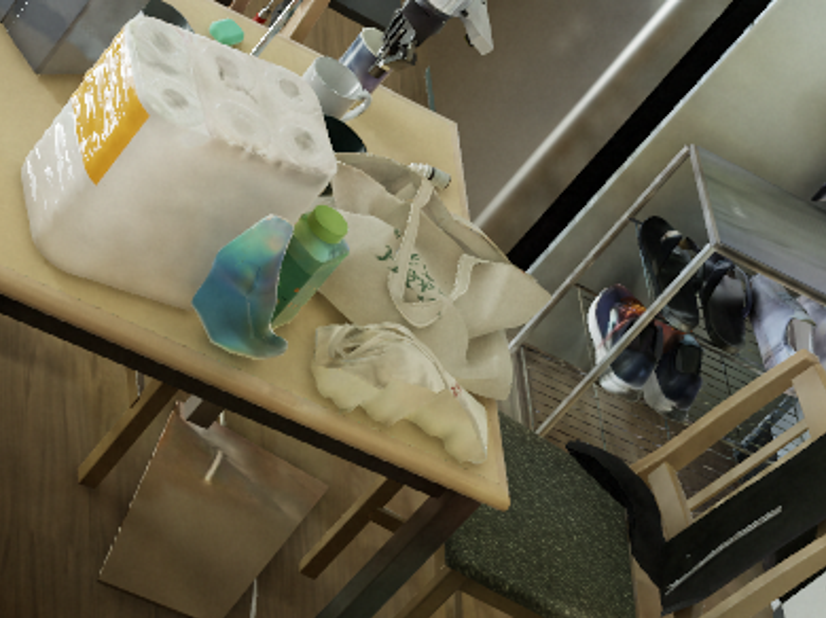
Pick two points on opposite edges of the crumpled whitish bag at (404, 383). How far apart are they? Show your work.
Physical size: about 13.1 cm
Opposite edges: (387, 426), (422, 343)
Size in pixels = sqrt((422 - 387)^2 + (426 - 343)^2) = 90 px
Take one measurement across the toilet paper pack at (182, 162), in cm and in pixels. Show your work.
Physical size: about 37.8 cm
Opposite edges: (97, 281), (258, 58)
Size in pixels = sqrt((258 - 97)^2 + (281 - 58)^2) = 275 px
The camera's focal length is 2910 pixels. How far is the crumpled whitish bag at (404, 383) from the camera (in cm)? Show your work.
Distance = focal length * physical size / size in pixels = 2910 * 13.1 / 90 = 423.6 cm
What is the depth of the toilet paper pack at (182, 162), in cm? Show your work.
Distance = focal length * physical size / size in pixels = 2910 * 37.8 / 275 = 400.0 cm
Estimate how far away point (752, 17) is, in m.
5.559
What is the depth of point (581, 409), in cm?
603.7
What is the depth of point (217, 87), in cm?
390.2
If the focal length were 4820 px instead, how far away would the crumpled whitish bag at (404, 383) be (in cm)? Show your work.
Distance = focal length * physical size / size in pixels = 4820 * 13.1 / 90 = 701.6 cm
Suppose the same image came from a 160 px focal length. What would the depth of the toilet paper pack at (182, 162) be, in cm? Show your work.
Distance = focal length * physical size / size in pixels = 160 * 37.8 / 275 = 22.0 cm
